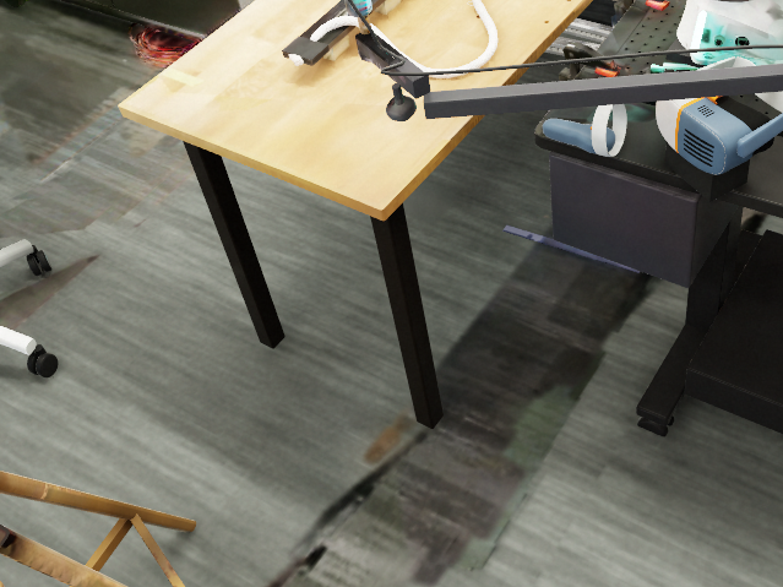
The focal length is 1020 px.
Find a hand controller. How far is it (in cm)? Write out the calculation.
Position in the image: (575, 131)
Endpoints: (543, 130), (626, 130)
Span in pixels = 626 - 543 = 83 px
True span ≈ 13.4 cm
Depth = focal length × true span / span in pixels = 1020 × 13.4 / 83 = 164.7 cm
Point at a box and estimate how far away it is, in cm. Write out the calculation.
Position in the image: (604, 221)
Endpoints: (551, 199), (714, 247)
Span in pixels = √((714 - 551)² + (247 - 199)²) = 170 px
True span ≈ 29.1 cm
Depth = focal length × true span / span in pixels = 1020 × 29.1 / 170 = 174.6 cm
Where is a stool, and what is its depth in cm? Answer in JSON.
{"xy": [31, 554], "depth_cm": 130.1}
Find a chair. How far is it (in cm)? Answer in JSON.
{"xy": [36, 359], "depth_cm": 234.9}
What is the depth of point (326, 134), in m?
1.734
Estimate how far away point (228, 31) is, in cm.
198.2
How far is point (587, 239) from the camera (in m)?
1.784
